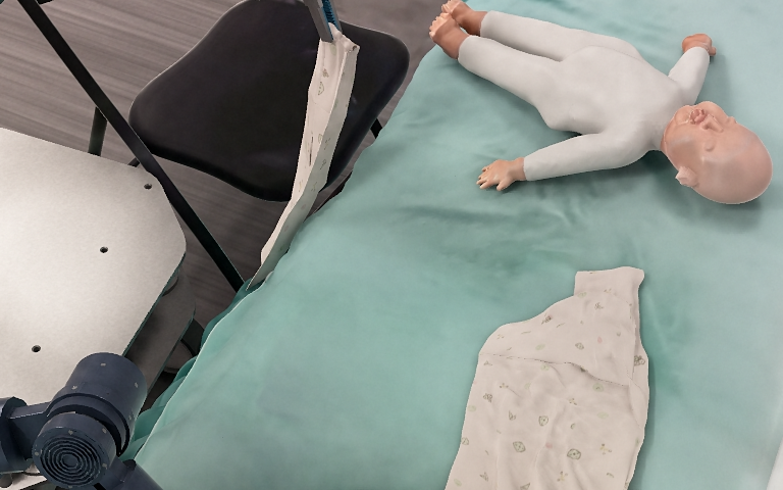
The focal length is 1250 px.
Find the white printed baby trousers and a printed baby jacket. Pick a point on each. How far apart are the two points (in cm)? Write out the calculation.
White printed baby trousers: at (330, 74), depth ≈ 156.1 cm
Printed baby jacket: at (521, 433), depth ≈ 137.4 cm
Difference across the image ≈ 47.3 cm
Depth difference = 156.1 − 137.4 = 18.7 cm
Straight-line distance = √(difference across the image² + depth difference²) = √(47.3² + 18.7²) = 50.9 cm
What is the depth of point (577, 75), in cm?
163.1
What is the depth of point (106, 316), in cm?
180.0
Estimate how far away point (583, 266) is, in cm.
153.7
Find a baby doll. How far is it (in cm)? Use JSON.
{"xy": [536, 52], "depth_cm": 172.3}
